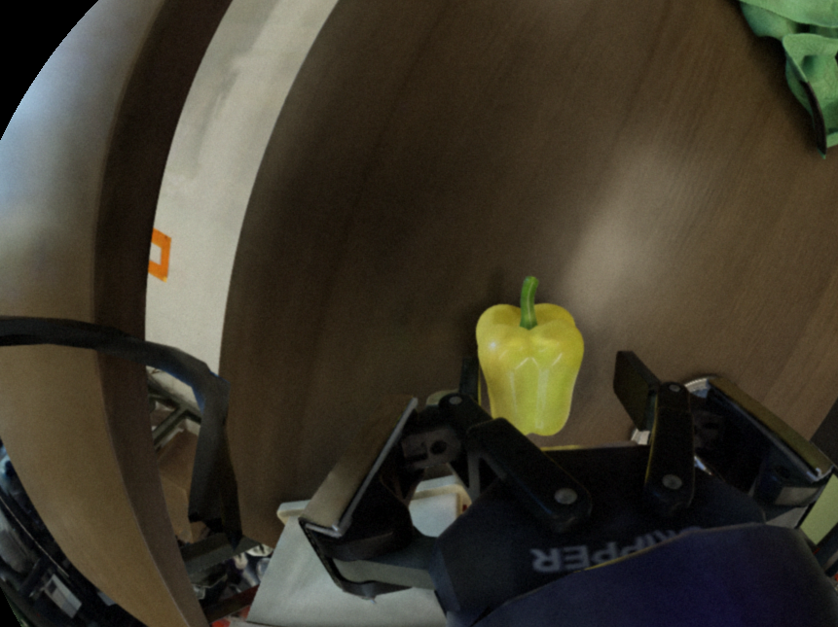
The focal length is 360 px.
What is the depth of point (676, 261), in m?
0.158
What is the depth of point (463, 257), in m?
0.161
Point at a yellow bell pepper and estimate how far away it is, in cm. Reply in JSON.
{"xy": [522, 349], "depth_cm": 13.3}
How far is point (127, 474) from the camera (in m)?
0.057
